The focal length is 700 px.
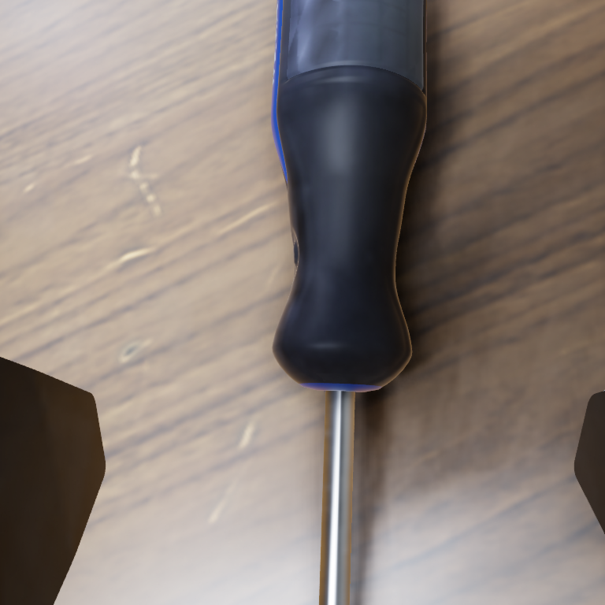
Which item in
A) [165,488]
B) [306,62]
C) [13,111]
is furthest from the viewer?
[13,111]

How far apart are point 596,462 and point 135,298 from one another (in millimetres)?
120

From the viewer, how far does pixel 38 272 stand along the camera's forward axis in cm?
17.8

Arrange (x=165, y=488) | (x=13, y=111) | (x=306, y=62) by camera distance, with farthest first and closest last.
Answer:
(x=13, y=111), (x=165, y=488), (x=306, y=62)

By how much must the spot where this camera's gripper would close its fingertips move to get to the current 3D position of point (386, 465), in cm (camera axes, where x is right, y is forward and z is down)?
(1.4, 6.8, 2.0)

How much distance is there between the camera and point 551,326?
152 mm

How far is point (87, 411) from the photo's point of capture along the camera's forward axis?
0.079 m

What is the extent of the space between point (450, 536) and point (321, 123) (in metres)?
0.089

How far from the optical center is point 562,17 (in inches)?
6.54

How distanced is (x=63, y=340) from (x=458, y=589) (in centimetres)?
10.8

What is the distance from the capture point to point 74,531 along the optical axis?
2.93 inches

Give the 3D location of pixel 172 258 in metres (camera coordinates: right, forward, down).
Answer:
(-0.032, 0.172, -0.011)

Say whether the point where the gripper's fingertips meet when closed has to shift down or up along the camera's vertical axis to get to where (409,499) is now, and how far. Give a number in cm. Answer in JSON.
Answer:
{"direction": "down", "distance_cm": 2.7}

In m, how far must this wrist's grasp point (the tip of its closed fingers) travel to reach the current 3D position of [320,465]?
0.074

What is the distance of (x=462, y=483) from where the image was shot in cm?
14.9

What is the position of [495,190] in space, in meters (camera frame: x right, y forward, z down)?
(0.044, 0.161, -0.026)

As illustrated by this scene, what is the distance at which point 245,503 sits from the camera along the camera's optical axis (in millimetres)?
156

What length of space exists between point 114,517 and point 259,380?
0.046 m

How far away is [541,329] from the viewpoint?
0.152 metres

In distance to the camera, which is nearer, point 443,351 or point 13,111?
point 443,351

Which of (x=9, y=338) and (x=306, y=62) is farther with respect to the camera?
(x=9, y=338)

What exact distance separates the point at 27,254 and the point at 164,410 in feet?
0.183

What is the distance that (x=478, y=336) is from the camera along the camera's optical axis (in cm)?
15.4

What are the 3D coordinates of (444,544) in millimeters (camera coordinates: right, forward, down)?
(30, 147, 51)

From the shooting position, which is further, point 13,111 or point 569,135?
point 13,111

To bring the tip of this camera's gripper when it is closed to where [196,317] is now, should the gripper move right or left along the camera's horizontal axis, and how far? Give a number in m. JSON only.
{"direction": "left", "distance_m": 0.030}

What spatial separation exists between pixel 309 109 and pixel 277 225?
0.119ft
